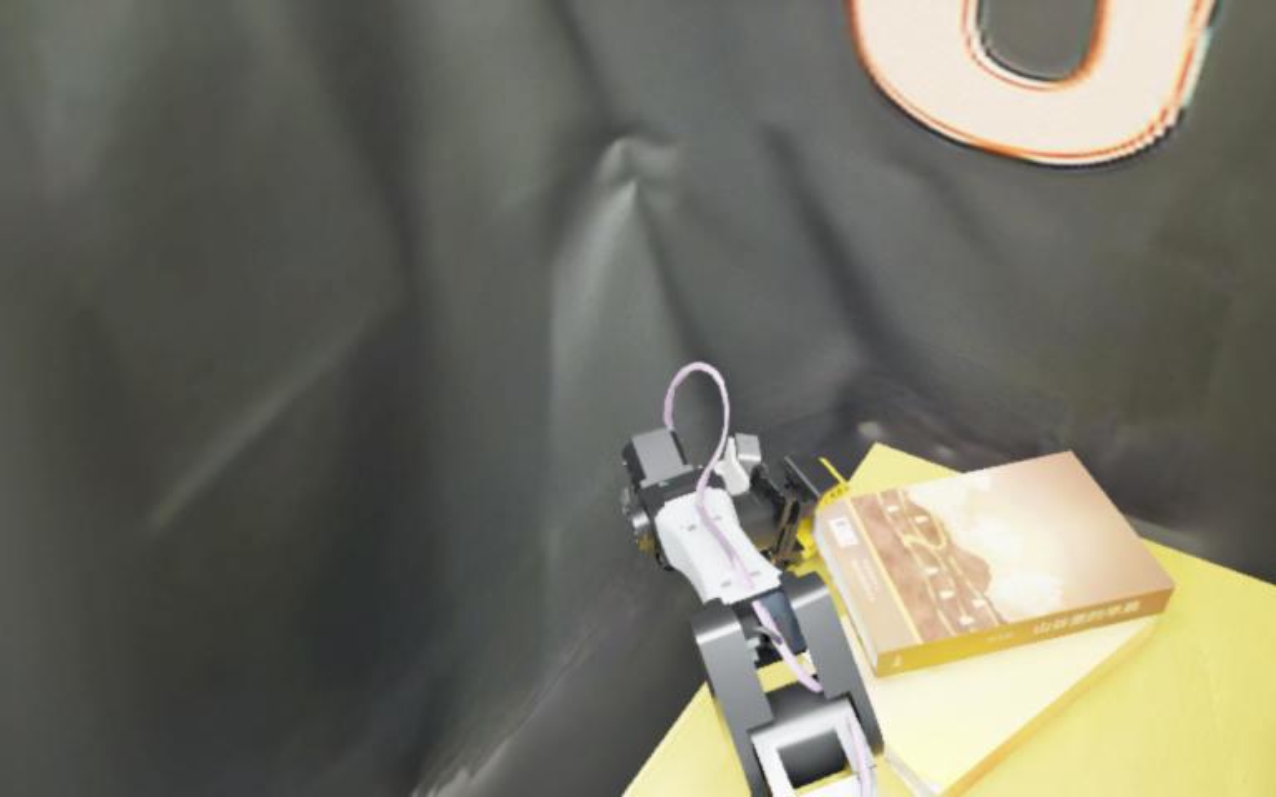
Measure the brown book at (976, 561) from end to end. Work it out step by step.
Physical size ≈ 27.3 cm
Edge pixels: (837, 594), (1131, 526)
Size in the image = √((1131 − 837)² + (594 − 526)²) = 302 px
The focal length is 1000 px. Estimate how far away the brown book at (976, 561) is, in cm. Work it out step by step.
Depth = focal length × physical size / size in the image = 1000 × 27.3 / 302 = 90.4 cm
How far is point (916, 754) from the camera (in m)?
0.83
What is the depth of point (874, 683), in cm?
88.1
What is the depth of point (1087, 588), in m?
0.86
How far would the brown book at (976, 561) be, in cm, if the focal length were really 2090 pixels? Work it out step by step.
Depth = focal length × physical size / size in the image = 2090 × 27.3 / 302 = 188.9 cm
